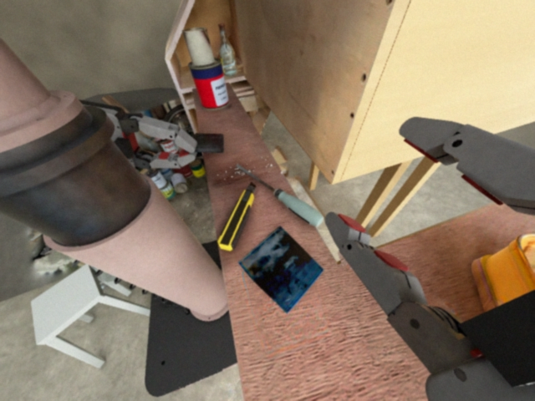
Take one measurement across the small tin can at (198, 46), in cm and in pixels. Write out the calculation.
Actual size ≈ 6.8 cm
Edges: (188, 49), (210, 43)
Size in the image = √((210 − 188)² + (49 − 43)²) = 23 px
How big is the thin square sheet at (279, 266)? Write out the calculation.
Actual size ≈ 9.9 cm
Edges: (258, 244), (305, 292)
Size in the image = √((305 − 258)² + (292 − 244)²) = 67 px
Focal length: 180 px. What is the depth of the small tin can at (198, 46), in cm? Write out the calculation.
Distance from the camera = focal length × actual size ÷ size in the image = 180 × 6.8 ÷ 23 = 53.2 cm
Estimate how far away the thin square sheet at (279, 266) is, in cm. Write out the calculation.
Distance from the camera = focal length × actual size ÷ size in the image = 180 × 9.9 ÷ 67 = 26.6 cm
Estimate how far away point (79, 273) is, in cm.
72.1
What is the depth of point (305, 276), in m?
0.260
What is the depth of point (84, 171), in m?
0.196
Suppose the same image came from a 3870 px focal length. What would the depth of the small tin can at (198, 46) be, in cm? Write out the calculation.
Distance from the camera = focal length × actual size ÷ size in the image = 3870 × 6.8 ÷ 23 = 1144.2 cm
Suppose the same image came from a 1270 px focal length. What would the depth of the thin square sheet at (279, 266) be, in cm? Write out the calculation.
Distance from the camera = focal length × actual size ÷ size in the image = 1270 × 9.9 ÷ 67 = 187.7 cm
